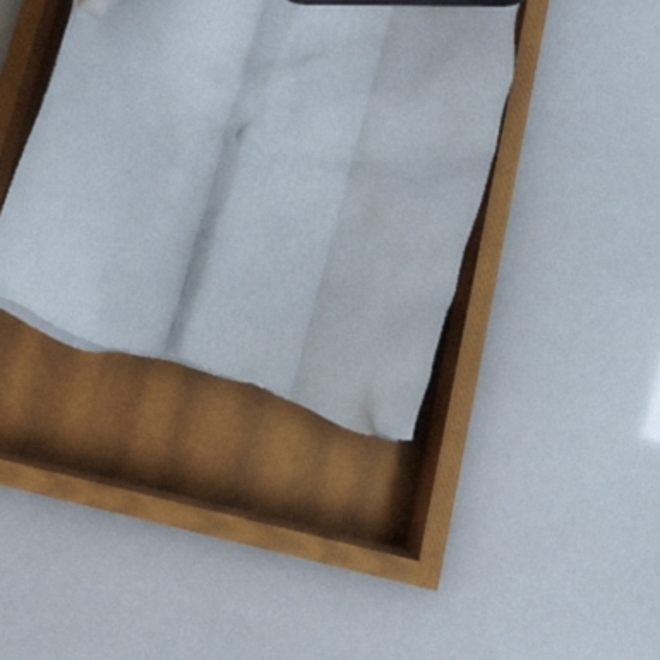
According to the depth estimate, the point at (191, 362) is 27.8 cm from the camera.
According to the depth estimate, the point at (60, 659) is 28.3 cm from the camera.
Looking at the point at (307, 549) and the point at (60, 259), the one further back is the point at (307, 549).
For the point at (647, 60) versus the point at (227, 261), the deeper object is the point at (647, 60).
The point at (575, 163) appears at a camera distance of 32.5 cm.
